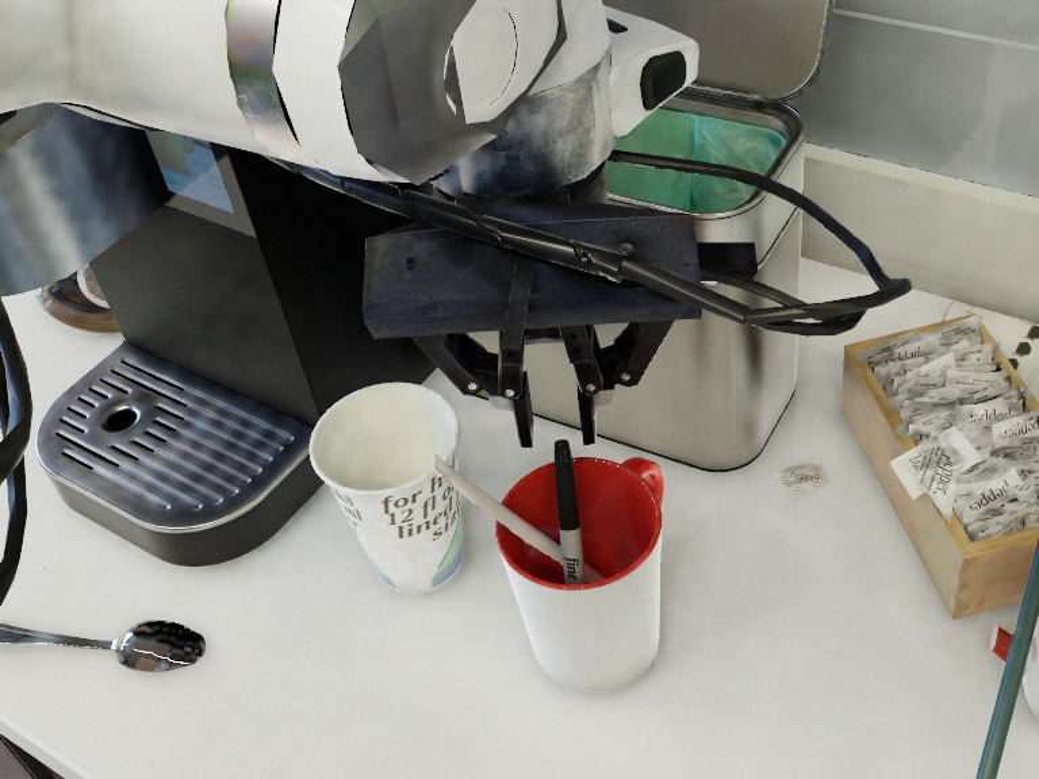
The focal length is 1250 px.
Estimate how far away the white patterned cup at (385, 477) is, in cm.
80.3
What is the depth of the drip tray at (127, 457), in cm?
88.8
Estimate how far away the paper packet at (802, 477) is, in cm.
82.4
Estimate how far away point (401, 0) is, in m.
0.374
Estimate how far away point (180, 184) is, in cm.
73.4
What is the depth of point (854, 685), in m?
0.703
